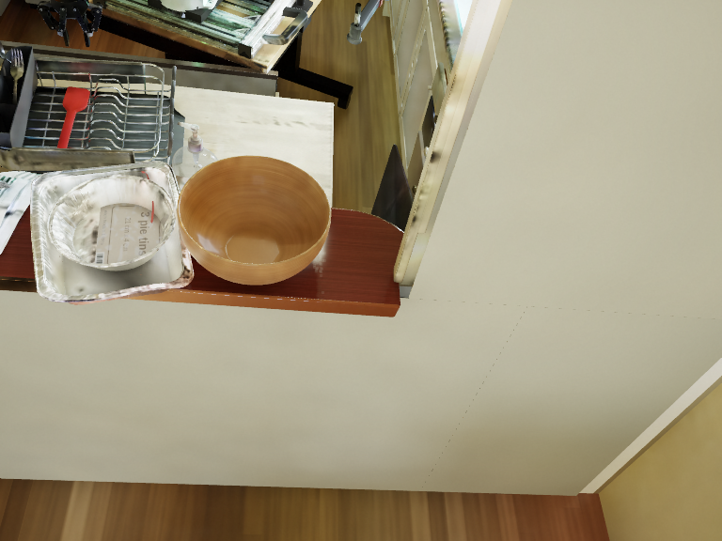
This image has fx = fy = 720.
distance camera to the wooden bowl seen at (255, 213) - 4.7 ft.
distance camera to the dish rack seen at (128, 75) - 5.9 ft.
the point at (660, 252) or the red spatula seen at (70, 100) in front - The point at (660, 252).
